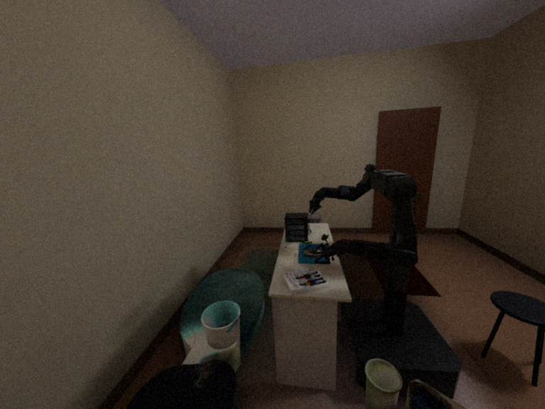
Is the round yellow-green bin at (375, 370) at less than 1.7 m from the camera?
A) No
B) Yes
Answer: B)
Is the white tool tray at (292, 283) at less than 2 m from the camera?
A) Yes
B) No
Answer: A)
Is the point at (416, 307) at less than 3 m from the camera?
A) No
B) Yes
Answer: B)
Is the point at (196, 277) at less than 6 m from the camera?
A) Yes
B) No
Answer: A)
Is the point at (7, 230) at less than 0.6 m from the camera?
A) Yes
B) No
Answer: B)
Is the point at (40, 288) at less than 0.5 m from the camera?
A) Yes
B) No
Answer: B)
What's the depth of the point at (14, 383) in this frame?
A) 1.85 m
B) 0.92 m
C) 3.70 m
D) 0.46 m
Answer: B)
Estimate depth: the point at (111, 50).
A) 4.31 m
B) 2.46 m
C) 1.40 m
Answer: C)
